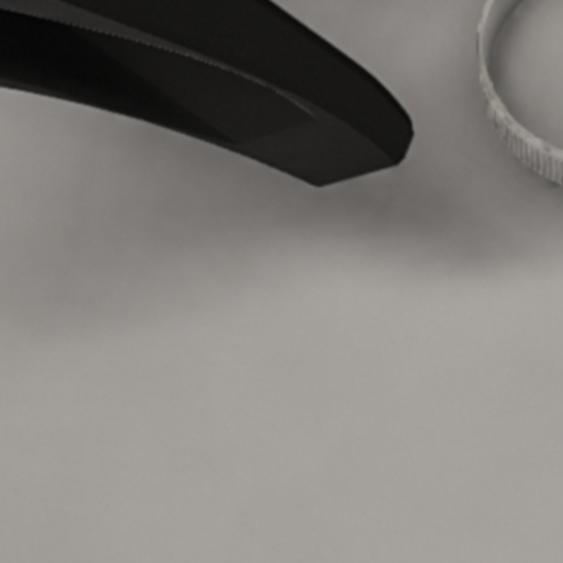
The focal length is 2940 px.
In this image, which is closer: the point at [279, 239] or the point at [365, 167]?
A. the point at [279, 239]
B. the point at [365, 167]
B.
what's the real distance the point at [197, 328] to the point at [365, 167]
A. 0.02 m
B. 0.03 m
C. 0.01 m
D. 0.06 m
D.
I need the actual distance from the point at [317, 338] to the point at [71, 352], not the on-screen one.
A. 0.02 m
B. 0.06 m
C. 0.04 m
C.
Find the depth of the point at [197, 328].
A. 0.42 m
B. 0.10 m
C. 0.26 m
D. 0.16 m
A.
